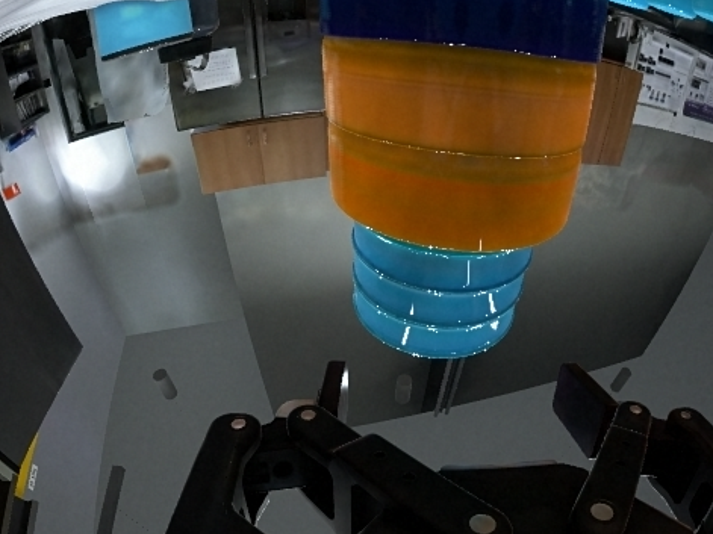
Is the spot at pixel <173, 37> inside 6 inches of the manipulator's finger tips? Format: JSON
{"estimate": false}
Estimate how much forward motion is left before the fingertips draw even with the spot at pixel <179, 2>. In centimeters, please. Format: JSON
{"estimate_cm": 15.5}
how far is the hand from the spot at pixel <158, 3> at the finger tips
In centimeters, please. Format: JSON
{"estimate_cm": 34.4}
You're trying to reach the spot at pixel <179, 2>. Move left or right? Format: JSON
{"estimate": "left"}
